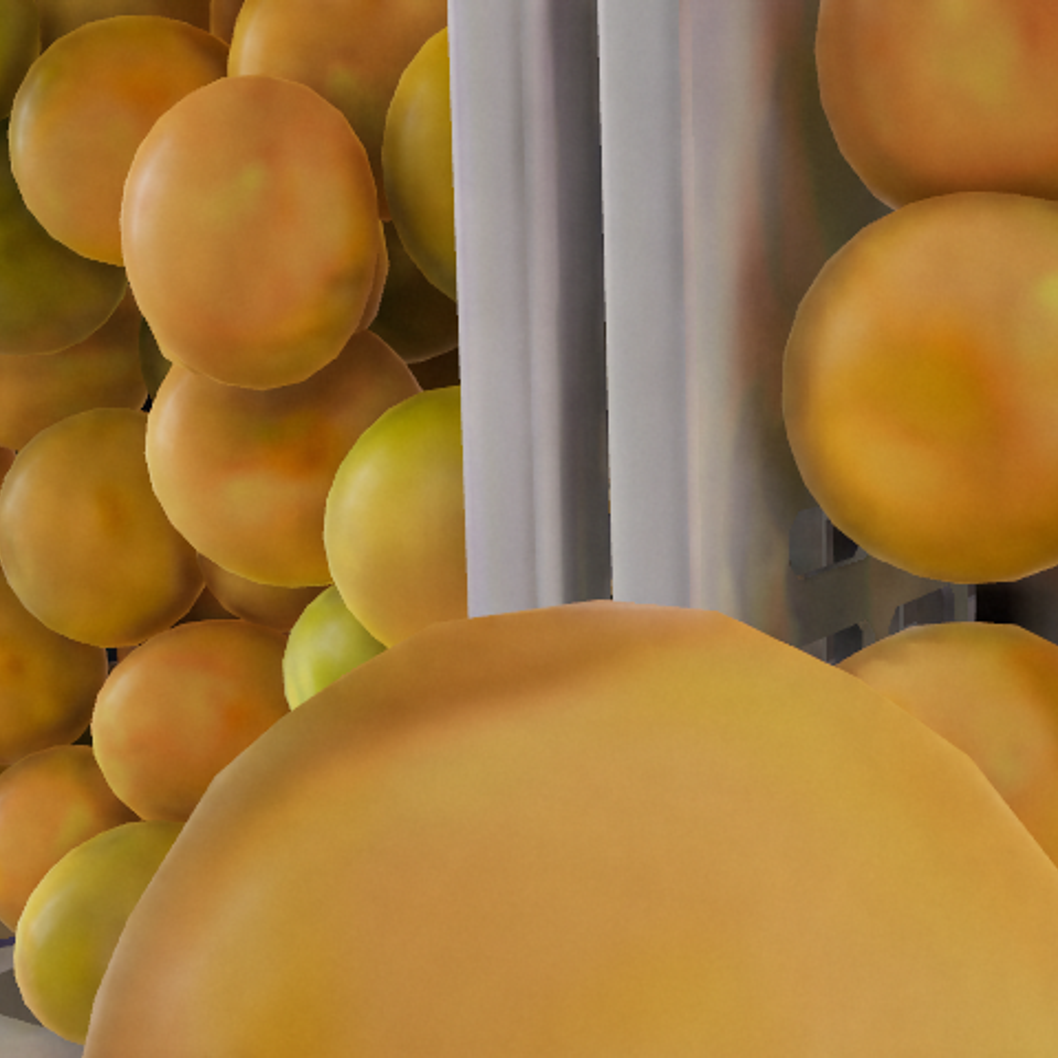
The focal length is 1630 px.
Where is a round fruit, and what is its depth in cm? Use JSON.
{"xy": [992, 355], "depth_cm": 22.2}
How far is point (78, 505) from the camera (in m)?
0.40
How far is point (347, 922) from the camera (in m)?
0.08
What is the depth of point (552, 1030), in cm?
7.1
